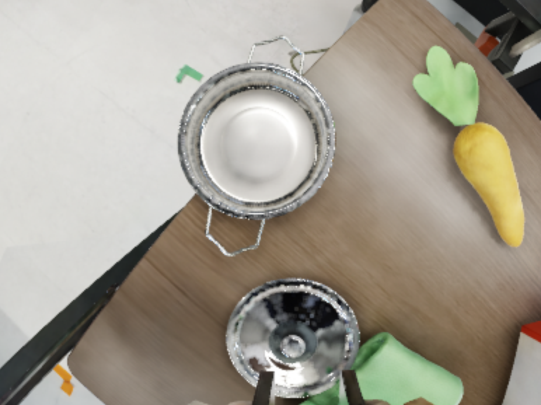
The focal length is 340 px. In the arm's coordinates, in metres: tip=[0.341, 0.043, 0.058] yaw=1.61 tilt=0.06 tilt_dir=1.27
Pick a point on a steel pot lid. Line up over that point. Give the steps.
Steel pot lid: at (266, 332)
Where the gripper would land: (298, 328)
Error right in the picture ≈ -0.023 m
Error up in the picture ≈ -0.003 m
Picture right, in the arm's axes = (cos(yaw), sin(yaw)) = (cos(1.61), sin(1.61)) = (-0.039, 0.999)
Picture up, in the arm's axes = (-sin(yaw), cos(yaw)) = (-0.999, -0.039)
Move = error right · picture right + error up · picture up = -0.023 · (-0.039, 0.999) + (-0.003) · (-0.999, -0.039) = (0.004, -0.023) m
Goal = tip + move = (0.341, 0.043) + (0.004, -0.023) = (0.345, 0.020) m
Distance to move = √(0.004² + (-0.023)²) = 0.023 m
Lined up before moving (within 0.02 m)? 0.023 ≥ 0.02, so no
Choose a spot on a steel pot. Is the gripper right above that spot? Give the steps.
Steel pot: at (261, 152)
Where the gripper would land: (298, 328)
Error right in the picture ≈ -0.025 m
Error up in the picture ≈ 0.127 m
Picture right, in the arm's axes = (cos(yaw), sin(yaw)) = (cos(1.61), sin(1.61)) = (-0.039, 0.999)
Picture up, in the arm's axes = (-sin(yaw), cos(yaw)) = (-0.999, -0.039)
Move = error right · picture right + error up · picture up = -0.025 · (-0.039, 0.999) + 0.127 · (-0.999, -0.039) = (-0.126, -0.030) m
Goal = tip + move = (0.341, 0.043) + (-0.126, -0.030) = (0.215, 0.013) m
Distance to move = √((-0.126)² + (-0.030)²) = 0.130 m
Lined up (within 0.02 m)? 0.130 ≥ 0.02, so no
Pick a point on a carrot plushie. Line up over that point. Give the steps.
Carrot plushie: at (494, 168)
Where the gripper would land: (298, 328)
Error right in the picture ≈ 0.136 m
Error up in the picture ≈ 0.115 m
Picture right, in the arm's axes = (cos(yaw), sin(yaw)) = (cos(1.61), sin(1.61)) = (-0.039, 0.999)
Picture up, in the arm's axes = (-sin(yaw), cos(yaw)) = (-0.999, -0.039)
Move = error right · picture right + error up · picture up = 0.136 · (-0.039, 0.999) + 0.115 · (-0.999, -0.039) = (-0.120, 0.131) m
Goal = tip + move = (0.341, 0.043) + (-0.120, 0.131) = (0.221, 0.174) m
Distance to move = √((-0.120)² + 0.131²) = 0.178 m
Lined up before moving (within 0.02 m)? 0.178 ≥ 0.02, so no
